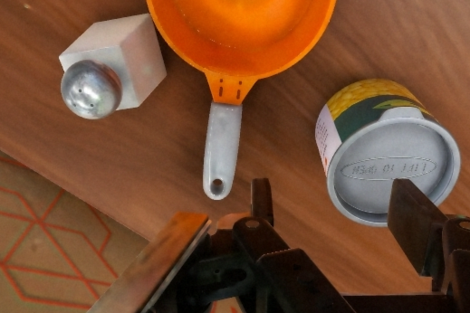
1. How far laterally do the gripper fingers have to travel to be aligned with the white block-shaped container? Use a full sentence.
For the fingers to line up with the white block-shaped container, the hand should shift 9.6cm to the left.
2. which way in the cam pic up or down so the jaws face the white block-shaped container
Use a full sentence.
To point straight at the white block-shaped container, the robot's hand shifts in its camera picture up.
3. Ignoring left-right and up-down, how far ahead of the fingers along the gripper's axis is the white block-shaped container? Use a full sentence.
The forward offset of the white block-shaped container from the gripper's fingertips along the gripper's pointing direction is 1.5cm.
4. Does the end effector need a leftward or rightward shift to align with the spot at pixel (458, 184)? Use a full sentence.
The side of the gripper that the spot at pixel (458, 184) is on is the right.
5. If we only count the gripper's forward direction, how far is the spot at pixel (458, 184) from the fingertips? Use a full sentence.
The approach depth from the fingertips to the spot at pixel (458, 184) is about 10.1cm.
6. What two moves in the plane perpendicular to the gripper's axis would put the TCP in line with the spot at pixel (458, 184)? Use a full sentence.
To center the spot at pixel (458, 184) on the tool axis, the gripper moves 11.0cm to the right and 3.8cm down.
